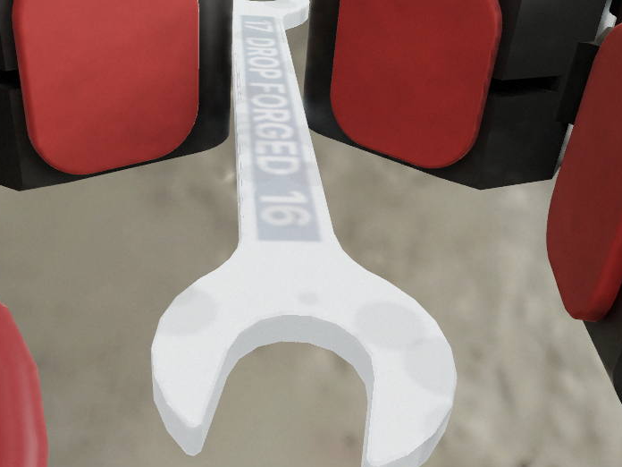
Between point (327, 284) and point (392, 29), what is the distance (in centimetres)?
5.1

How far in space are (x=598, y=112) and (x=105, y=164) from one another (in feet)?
0.246

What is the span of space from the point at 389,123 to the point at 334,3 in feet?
0.080

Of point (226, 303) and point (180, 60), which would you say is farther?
point (180, 60)

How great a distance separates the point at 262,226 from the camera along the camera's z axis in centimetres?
9.9

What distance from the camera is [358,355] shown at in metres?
0.082

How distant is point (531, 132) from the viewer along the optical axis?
0.120 meters

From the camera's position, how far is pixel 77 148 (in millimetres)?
107

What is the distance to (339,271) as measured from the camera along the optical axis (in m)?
0.092

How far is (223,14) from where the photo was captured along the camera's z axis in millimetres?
117

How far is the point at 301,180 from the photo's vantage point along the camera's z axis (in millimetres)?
111

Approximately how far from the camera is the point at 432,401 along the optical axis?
7.4 cm

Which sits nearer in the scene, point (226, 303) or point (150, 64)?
point (226, 303)

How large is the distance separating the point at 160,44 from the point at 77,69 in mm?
14

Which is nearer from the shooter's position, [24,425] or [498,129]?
[498,129]

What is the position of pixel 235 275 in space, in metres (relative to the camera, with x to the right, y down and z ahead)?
(-0.010, 0.006, 0.089)

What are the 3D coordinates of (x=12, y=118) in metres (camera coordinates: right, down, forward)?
(-0.046, -0.018, 0.100)
